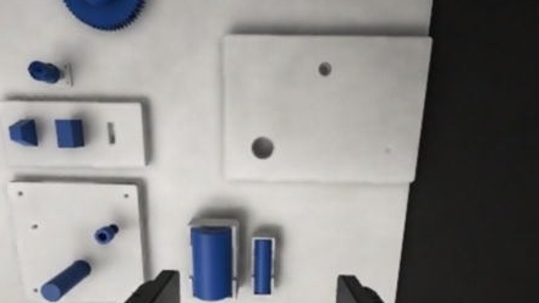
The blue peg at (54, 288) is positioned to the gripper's left.
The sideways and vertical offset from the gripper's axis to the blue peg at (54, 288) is 15.7 centimeters to the left and 4.0 centimeters down.
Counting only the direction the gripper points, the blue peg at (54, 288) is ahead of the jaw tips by 9.1 centimeters.
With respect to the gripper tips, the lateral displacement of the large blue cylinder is 3.6 centimeters to the left.
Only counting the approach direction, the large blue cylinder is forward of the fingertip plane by 10.6 centimeters.
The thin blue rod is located 12.5 centimeters from the end effector's fingertips.
